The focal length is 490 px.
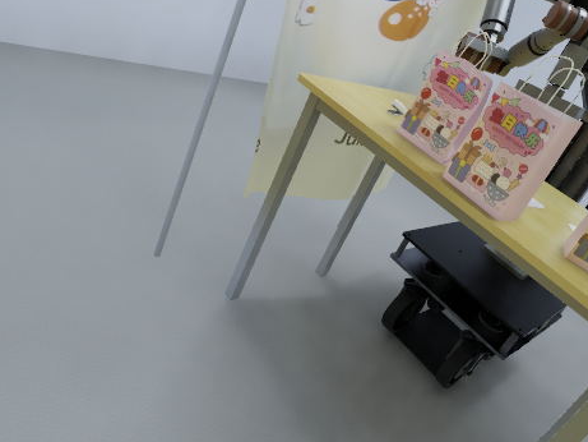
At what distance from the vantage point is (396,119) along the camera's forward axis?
1.243 m

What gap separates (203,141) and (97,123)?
0.487 m

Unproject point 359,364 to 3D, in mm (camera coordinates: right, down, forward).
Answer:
(206, 451, 1562)

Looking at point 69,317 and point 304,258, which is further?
point 304,258

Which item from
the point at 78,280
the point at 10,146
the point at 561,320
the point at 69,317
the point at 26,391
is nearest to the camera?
the point at 26,391

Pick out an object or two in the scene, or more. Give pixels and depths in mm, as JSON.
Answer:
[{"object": "pink paper bag", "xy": [526, 128], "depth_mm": 856}]

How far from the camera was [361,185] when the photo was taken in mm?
1689

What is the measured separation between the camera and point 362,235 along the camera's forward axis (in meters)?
2.280

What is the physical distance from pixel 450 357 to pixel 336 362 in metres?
0.358

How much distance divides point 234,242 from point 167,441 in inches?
32.52

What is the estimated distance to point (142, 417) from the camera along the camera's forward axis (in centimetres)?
115.8

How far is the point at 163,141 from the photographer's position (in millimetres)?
2293

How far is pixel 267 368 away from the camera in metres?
1.410

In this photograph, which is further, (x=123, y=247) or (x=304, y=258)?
(x=304, y=258)

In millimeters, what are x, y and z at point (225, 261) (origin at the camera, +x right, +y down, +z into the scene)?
(-237, 138, 1736)

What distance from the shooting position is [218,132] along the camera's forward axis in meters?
2.613

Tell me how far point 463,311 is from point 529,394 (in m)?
0.556

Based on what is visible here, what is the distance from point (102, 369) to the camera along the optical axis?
122.0 cm
